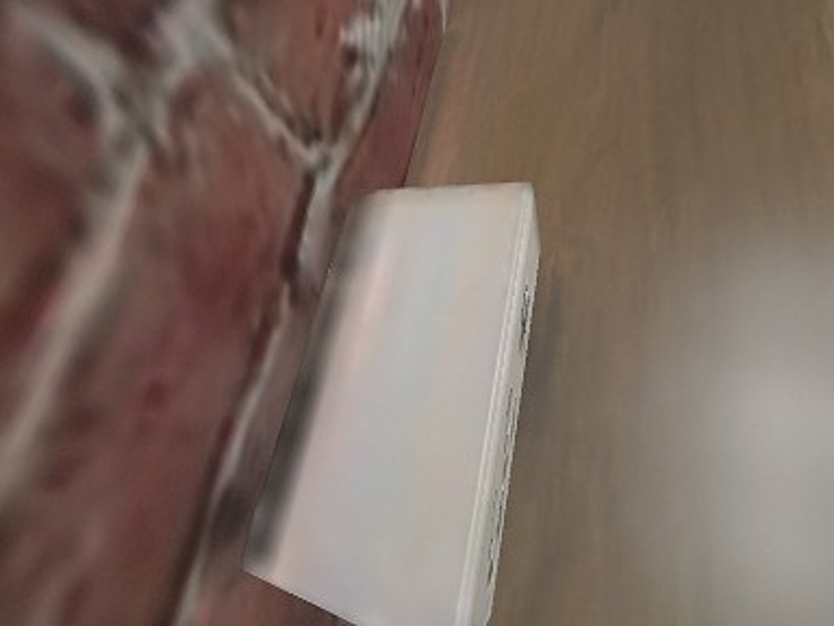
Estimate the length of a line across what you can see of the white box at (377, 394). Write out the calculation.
Real span ≈ 7.5 cm
Edges: (293, 383), (516, 414)
Apparent span = √((516 - 293)² + (414 - 383)²) = 225 px
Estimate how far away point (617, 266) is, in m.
0.161
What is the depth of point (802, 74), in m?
0.164
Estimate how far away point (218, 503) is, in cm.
11.8
